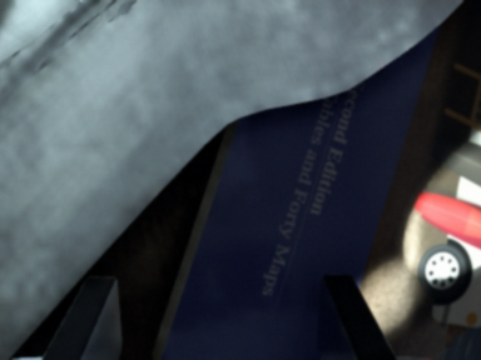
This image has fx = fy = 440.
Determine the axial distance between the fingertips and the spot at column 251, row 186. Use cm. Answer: 1.7
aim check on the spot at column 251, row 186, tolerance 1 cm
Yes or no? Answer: no
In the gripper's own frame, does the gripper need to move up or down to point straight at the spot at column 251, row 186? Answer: up
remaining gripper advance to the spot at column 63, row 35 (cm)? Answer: 0.8
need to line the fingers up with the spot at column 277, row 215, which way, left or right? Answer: right
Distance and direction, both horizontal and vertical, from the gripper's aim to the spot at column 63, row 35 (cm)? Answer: left 3.6; up 6.6
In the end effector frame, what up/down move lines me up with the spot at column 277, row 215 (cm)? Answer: up 1.8
